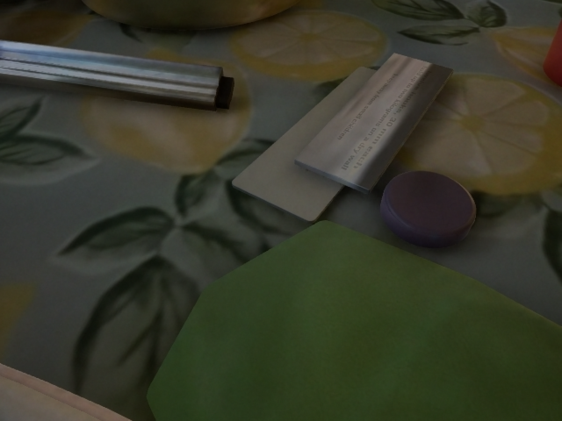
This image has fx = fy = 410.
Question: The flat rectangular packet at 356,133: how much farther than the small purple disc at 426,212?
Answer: 2.8 cm

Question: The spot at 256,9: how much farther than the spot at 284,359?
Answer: 11.9 cm

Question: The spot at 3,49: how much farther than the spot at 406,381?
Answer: 8.7 cm

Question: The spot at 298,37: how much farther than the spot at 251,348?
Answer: 11.5 cm

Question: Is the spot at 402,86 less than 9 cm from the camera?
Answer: no

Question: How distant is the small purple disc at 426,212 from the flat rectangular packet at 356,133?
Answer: 4.3 cm

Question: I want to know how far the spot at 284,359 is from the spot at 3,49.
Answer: 18.2 cm

